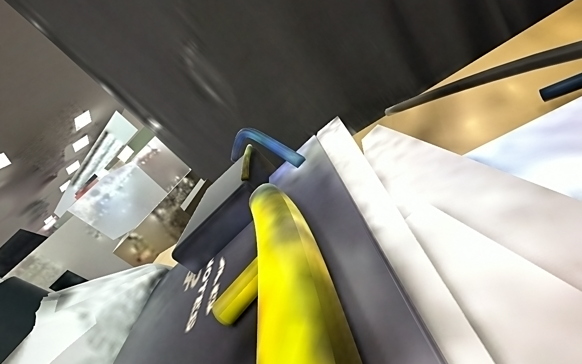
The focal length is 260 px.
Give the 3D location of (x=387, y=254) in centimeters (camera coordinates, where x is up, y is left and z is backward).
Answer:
(-2.2, -2.9, -7.9)

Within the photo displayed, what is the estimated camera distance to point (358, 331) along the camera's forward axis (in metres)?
0.063

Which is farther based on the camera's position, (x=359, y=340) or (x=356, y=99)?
(x=356, y=99)

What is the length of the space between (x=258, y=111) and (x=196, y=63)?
0.992 feet

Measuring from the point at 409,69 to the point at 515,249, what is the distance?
2.965 ft

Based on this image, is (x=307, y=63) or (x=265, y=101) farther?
(x=265, y=101)

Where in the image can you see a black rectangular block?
(223,214)

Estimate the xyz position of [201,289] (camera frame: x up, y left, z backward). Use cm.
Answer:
(-6.2, 5.2, -15.0)

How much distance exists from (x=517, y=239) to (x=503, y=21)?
92.0cm

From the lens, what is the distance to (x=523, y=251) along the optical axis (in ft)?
0.210

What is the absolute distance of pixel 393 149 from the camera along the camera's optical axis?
5.36 inches

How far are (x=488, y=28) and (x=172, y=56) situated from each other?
105.4cm

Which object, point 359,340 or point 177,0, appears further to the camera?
point 177,0

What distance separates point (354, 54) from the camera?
85.1 cm

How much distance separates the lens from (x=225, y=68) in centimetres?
99.7

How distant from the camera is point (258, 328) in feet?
0.216

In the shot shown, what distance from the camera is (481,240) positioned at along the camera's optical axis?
0.067 meters

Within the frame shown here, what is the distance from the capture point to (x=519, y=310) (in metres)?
0.053
